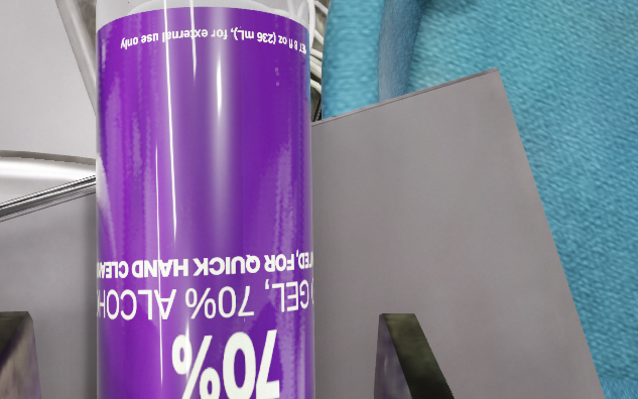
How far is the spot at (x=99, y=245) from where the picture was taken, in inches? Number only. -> 6.0
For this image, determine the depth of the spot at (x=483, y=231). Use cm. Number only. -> 21.3
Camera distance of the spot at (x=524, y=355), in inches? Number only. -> 8.5
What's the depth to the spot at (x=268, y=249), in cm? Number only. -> 14.6
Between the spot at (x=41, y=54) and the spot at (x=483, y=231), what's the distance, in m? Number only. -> 0.915
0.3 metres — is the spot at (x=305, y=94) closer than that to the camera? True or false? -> true
